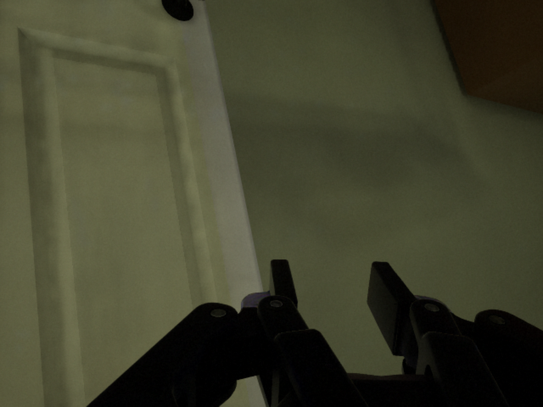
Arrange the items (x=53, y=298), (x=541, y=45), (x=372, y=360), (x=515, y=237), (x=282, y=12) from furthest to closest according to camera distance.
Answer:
(x=515, y=237), (x=541, y=45), (x=282, y=12), (x=372, y=360), (x=53, y=298)

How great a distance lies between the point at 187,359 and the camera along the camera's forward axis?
94mm

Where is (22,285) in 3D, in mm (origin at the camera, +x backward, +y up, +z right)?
(-486, -105, -320)

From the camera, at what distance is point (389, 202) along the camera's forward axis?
3.928 ft

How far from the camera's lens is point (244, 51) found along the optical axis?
1034 mm

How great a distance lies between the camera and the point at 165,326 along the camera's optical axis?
1.885 ft

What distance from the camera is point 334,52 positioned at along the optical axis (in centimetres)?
127.4

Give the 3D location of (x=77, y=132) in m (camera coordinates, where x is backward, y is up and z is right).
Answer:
(-0.585, 0.109, -0.299)

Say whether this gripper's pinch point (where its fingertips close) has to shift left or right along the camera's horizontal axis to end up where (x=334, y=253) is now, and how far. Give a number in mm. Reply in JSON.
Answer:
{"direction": "right", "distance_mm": 142}

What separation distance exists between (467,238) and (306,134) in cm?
77.9

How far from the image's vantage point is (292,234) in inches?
36.90

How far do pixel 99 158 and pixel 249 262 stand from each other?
1.007ft

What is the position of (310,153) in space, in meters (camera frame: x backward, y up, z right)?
(-1.061, 0.139, 0.111)

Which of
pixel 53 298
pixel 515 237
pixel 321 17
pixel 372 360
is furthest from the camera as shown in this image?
pixel 515 237

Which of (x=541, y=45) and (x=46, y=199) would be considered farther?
(x=541, y=45)

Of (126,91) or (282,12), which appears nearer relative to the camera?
(126,91)

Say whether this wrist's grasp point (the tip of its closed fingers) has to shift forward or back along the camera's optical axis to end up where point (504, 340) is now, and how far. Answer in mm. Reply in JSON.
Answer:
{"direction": "back", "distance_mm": 59}

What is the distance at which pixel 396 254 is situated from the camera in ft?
3.745

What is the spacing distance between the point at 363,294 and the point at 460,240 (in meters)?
0.573

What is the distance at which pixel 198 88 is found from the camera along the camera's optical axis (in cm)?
74.4

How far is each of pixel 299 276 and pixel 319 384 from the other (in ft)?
2.770

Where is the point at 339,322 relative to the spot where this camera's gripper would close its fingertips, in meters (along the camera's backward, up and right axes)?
(-0.769, -0.261, 0.144)

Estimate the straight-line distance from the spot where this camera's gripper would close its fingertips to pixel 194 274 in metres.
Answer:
0.494

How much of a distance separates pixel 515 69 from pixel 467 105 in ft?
0.760

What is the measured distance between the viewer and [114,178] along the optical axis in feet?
1.958

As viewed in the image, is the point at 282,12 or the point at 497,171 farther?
the point at 497,171

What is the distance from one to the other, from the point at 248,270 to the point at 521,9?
1635mm
